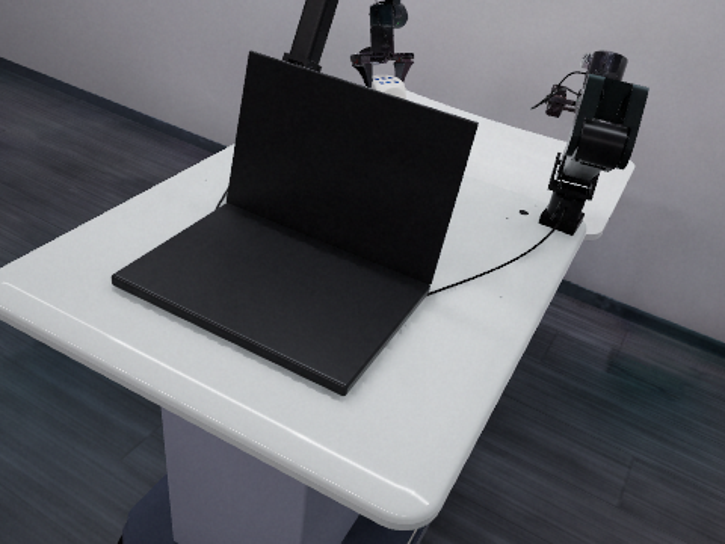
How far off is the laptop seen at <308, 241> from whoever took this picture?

~3.5 ft.

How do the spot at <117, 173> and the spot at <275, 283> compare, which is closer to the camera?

The spot at <275, 283>.

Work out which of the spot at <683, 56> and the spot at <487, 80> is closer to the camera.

The spot at <683, 56>.

